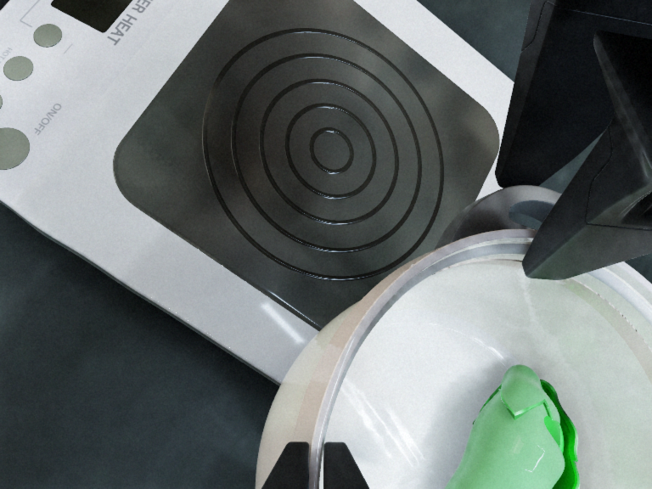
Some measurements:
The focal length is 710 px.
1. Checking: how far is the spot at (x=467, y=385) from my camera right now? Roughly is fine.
The camera is 8 inches from the spot at (x=467, y=385).
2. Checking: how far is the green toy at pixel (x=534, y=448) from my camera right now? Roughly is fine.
The camera is 7 inches from the green toy at pixel (x=534, y=448).
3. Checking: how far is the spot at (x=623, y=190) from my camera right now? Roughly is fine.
The camera is 5 inches from the spot at (x=623, y=190).
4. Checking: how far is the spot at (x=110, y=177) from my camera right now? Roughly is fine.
The camera is 8 inches from the spot at (x=110, y=177).
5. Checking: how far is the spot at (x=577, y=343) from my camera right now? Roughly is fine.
The camera is 8 inches from the spot at (x=577, y=343).
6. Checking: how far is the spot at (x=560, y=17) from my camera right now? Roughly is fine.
The camera is 6 inches from the spot at (x=560, y=17).
